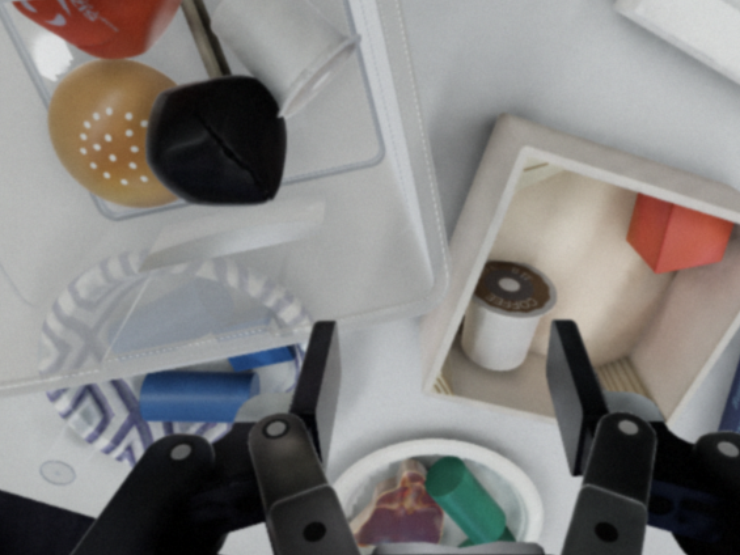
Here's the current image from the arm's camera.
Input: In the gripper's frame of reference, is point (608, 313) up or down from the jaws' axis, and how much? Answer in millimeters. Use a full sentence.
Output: The up/down move of the end effector in its own frame that lines it up with point (608, 313) is 87 millimeters down.
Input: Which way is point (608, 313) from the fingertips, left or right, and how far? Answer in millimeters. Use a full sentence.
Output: The left/right displacement of point (608, 313) relative to the tool tip is 101 millimeters to the right.
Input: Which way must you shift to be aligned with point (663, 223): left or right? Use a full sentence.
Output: Measured against the claw, point (663, 223) lies right.
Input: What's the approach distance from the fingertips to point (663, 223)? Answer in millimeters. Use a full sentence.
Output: The along-axis distance from the fingertips to point (663, 223) works out to 110 millimeters.
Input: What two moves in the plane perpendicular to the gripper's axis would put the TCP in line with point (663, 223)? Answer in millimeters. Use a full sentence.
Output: The sideways and vertical offset from the gripper's axis to point (663, 223) is 107 millimeters to the right and 15 millimeters down.
